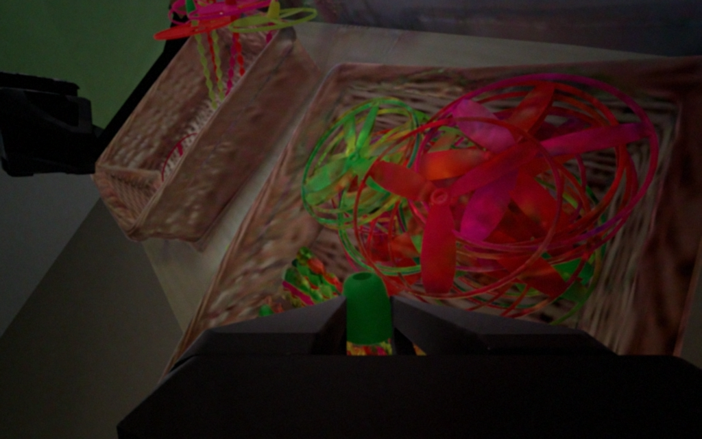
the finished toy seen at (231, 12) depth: 38 centimetres
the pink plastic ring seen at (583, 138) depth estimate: 17 centimetres
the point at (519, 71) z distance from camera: 21 centimetres
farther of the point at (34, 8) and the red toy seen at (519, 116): the point at (34, 8)
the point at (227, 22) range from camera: 45 centimetres
